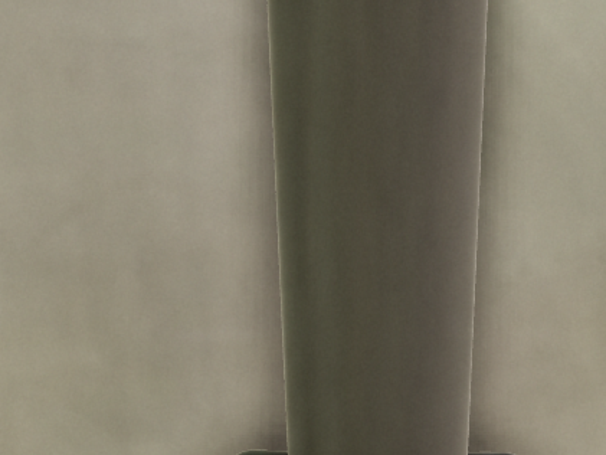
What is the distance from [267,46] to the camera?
8.4 centimetres

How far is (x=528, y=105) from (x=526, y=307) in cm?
1.8

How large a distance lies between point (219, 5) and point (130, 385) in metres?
0.034

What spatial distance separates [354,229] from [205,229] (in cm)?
2.7

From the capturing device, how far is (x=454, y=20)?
0.198 ft

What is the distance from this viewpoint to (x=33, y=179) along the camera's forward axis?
0.087 metres

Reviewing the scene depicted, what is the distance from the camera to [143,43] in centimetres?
8.4

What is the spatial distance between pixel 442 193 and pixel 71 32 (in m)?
0.038

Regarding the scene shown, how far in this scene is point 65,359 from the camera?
0.294 ft

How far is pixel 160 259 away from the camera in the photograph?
88 millimetres

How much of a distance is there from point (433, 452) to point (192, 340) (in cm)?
2.9

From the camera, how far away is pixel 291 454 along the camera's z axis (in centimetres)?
7.0

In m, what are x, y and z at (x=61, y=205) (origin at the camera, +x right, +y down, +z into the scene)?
(-0.020, -0.002, 0.087)

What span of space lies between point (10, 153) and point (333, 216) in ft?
0.117

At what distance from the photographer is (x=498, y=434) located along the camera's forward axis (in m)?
0.090

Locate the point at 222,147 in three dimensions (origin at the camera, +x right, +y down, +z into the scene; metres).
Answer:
(-0.007, -0.007, 0.086)

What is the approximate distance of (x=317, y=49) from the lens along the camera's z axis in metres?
0.061

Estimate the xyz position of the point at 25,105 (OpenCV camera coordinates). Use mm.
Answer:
(-23, -10, 86)
